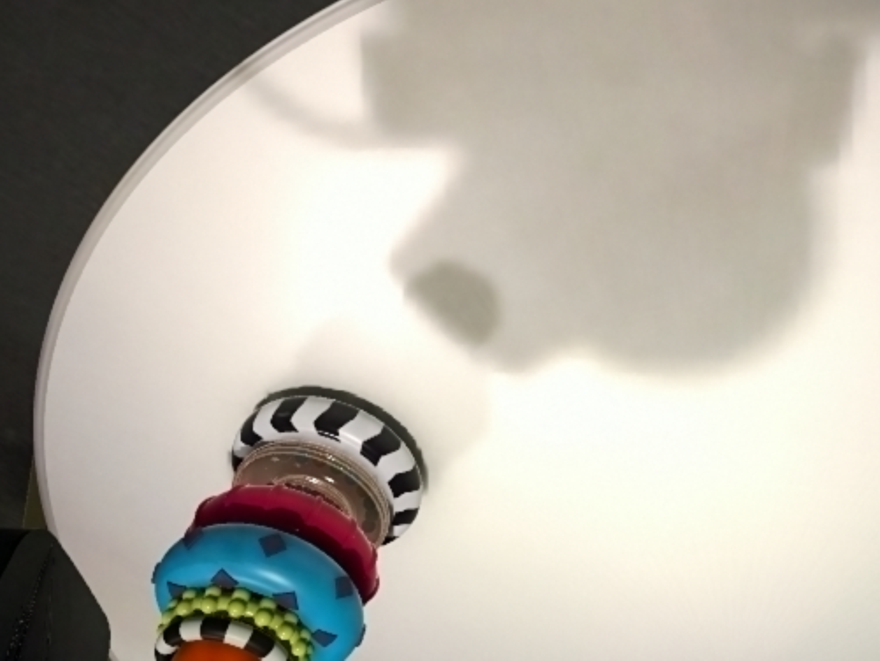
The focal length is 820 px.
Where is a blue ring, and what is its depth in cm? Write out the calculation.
Pixel: (266, 561)
Edges: (165, 554), (363, 617)
Apparent span = sqrt((363 - 165)**2 + (617 - 554)**2) = 208 px
Physical span ~ 9.1 cm
Distance = focal length * physical span / apparent span = 820 * 9.1 / 208 = 35.9 cm
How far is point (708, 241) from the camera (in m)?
0.35
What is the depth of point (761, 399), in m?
0.40
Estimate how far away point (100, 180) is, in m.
1.67
